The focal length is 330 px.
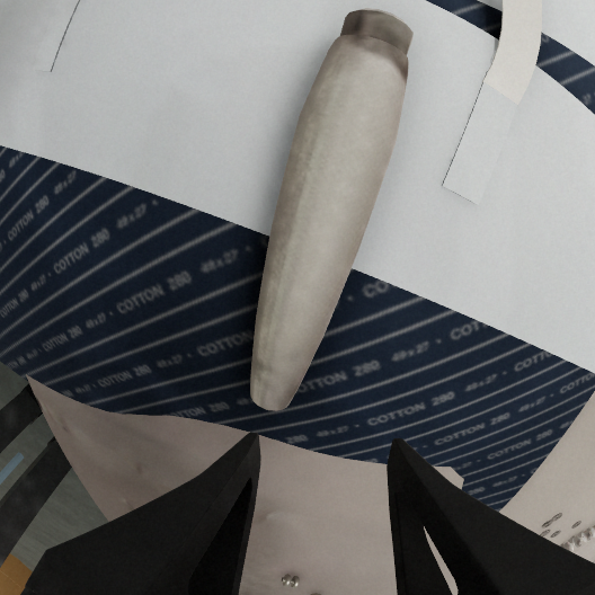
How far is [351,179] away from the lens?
8.6cm

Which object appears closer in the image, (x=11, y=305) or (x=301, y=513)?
(x=11, y=305)

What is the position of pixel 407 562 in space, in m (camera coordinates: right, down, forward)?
(0.029, 0.073, 0.066)

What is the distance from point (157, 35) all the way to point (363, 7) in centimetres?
8.3

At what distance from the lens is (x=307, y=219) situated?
0.09m

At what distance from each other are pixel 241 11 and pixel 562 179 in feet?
0.49

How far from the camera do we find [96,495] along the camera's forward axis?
216 mm

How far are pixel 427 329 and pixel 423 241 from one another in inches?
1.48

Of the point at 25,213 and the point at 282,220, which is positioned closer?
the point at 282,220

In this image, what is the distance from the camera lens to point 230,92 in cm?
10.6

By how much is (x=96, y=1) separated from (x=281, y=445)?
24.9cm

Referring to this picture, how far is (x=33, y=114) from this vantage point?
0.11 metres

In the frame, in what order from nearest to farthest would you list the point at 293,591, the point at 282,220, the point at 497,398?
the point at 282,220, the point at 497,398, the point at 293,591

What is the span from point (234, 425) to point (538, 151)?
19.5 centimetres

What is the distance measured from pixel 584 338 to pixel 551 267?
5.1 centimetres

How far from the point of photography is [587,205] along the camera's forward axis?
0.338 feet

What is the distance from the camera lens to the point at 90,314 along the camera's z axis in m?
0.14

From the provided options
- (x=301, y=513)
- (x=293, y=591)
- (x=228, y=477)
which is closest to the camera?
(x=228, y=477)

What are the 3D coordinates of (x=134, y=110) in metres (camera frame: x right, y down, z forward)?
(-0.068, -0.076, 0.110)

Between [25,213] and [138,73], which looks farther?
[25,213]

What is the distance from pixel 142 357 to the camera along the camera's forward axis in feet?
0.50

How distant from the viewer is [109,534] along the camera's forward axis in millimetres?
39

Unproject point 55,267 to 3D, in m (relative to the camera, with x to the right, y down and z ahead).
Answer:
(-0.124, -0.015, 0.138)
